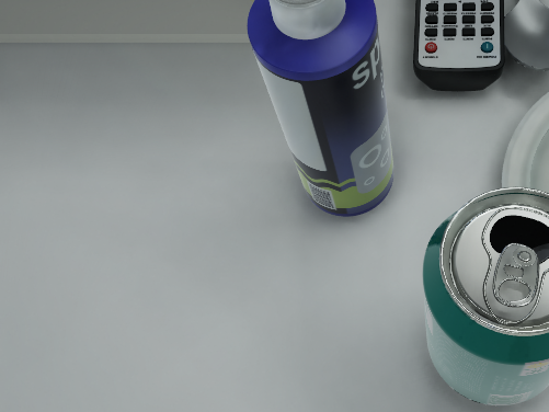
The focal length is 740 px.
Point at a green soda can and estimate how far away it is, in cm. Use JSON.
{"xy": [528, 288], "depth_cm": 24.9}
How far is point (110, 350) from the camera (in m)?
0.383
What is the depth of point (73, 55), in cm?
46.4
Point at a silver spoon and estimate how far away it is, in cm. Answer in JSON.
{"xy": [533, 44], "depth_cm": 42.7}
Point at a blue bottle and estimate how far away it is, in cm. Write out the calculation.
Pixel: (349, 158)
Opposite edges: (275, 109), (384, 81)
Apparent size = sqrt((384 - 275)^2 + (109 - 81)^2) = 113 px
Real size: about 4.8 cm
Depth = focal length * real size / apparent size = 740 * 4.8 / 113 = 31.4 cm
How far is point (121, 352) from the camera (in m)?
0.382
